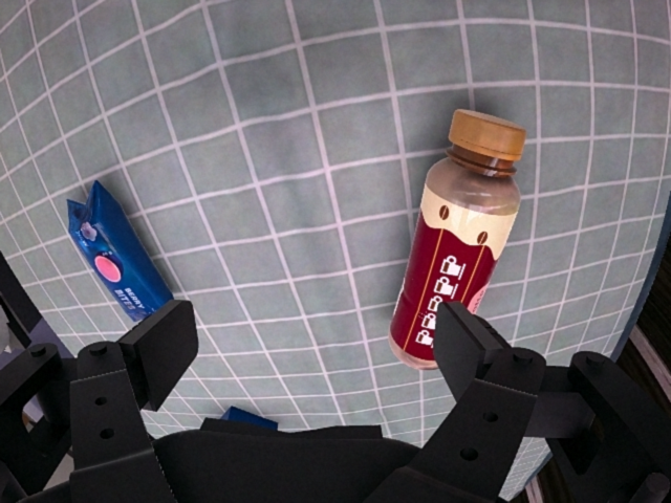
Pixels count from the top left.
Q: How far must I translate sideways so my jaws align with the blue pouch? Tell me briefly.
A: 0.146 m left or so.
Q: The spot at (429, 135) sits on which side of the fingers, left or right? Tell me briefly.
A: Right, I think.
Q: What two moves in the plane at right angles to the fingers would put the TCP in line with the coffee bottle at (460, 244)? Answer in a sentence.
A: Move the gripper 0.072 m right and 0.018 m up.
Q: What side-to-side motion aligns the claw with the spot at (304, 47)? Tell me briefly.
A: Approximately 0.009 m left.
Q: If I wanted my jaws lined up with the spot at (420, 97), how far would I slide sideways? Tell me briefly.
A: Roughly 0.057 m right.
